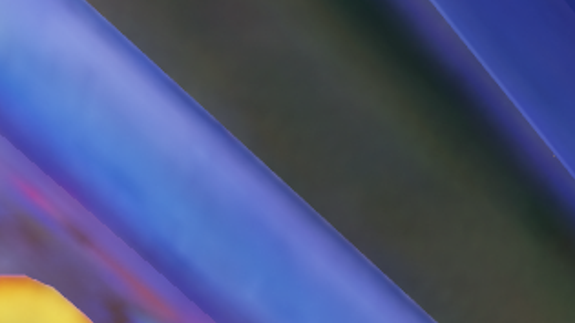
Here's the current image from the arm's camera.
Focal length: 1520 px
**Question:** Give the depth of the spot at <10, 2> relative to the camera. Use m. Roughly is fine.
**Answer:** approx. 0.17 m

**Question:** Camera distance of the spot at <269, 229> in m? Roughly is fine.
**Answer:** approx. 0.17 m

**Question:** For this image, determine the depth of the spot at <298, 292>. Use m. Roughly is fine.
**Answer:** approx. 0.17 m

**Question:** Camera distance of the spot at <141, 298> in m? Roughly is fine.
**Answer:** approx. 0.18 m

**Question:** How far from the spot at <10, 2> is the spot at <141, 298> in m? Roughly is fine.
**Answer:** approx. 0.04 m

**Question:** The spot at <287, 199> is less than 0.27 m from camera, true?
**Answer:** yes

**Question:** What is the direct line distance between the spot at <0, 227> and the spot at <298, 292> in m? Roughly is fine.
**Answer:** approx. 0.04 m

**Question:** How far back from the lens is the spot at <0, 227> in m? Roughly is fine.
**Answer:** approx. 0.19 m

